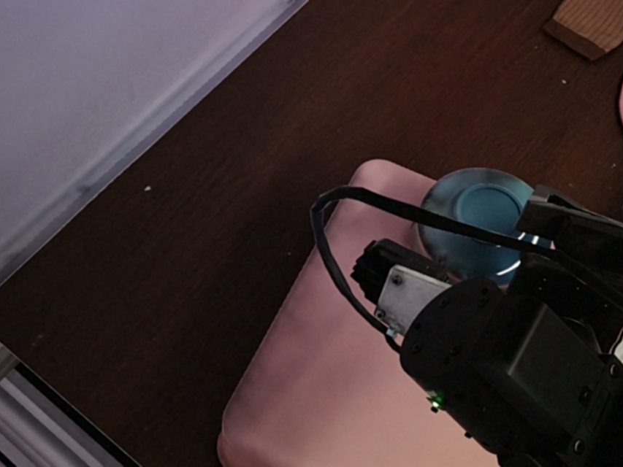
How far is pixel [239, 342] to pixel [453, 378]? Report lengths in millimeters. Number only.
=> 432
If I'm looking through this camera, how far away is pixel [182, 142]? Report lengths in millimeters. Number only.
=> 855
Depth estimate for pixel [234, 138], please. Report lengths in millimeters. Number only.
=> 859
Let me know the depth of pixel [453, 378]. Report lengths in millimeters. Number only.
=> 344
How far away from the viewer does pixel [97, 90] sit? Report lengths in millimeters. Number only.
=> 796
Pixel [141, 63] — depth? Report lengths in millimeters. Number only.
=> 829
